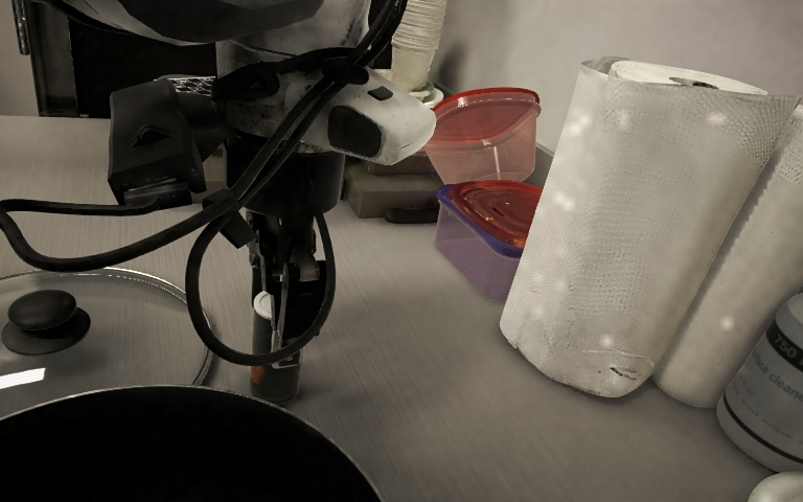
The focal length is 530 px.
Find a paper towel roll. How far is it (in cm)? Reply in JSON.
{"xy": [694, 164], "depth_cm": 39.3}
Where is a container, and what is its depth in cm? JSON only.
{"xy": [495, 286], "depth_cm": 60.0}
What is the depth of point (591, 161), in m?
0.42
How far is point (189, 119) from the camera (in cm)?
30.1
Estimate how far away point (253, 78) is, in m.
0.28
